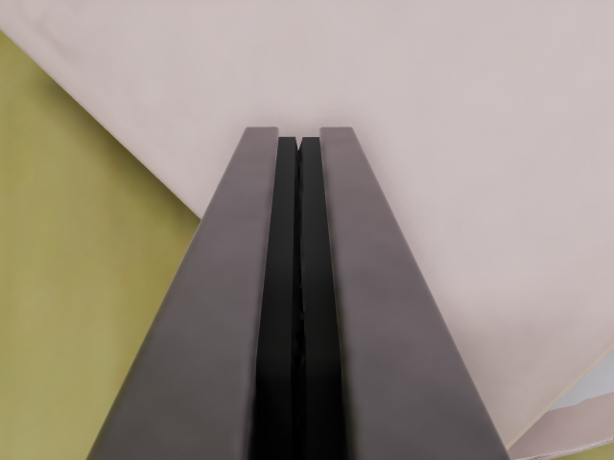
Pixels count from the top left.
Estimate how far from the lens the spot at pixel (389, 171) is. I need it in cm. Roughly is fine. 8 cm
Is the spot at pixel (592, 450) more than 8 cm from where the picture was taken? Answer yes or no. Yes
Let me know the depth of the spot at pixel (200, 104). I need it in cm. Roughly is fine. 9 cm
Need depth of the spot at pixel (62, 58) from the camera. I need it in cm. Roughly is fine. 10 cm
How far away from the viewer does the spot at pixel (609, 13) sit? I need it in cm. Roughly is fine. 6 cm
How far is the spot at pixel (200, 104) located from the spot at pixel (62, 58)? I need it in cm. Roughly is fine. 3 cm
